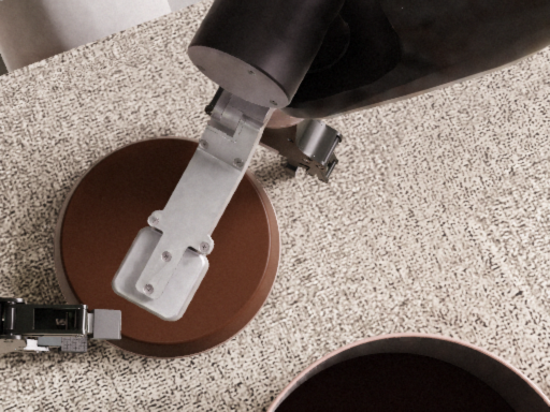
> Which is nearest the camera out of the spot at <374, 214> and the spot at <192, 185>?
Closer: the spot at <192, 185>
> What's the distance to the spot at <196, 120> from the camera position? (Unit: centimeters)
91.7 centimetres or so.
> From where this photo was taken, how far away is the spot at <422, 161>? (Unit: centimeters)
That's 91.5 centimetres.
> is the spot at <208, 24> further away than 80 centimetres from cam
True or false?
False
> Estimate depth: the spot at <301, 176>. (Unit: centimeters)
91.0 centimetres.
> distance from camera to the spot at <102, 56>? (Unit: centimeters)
About 92.6 centimetres.
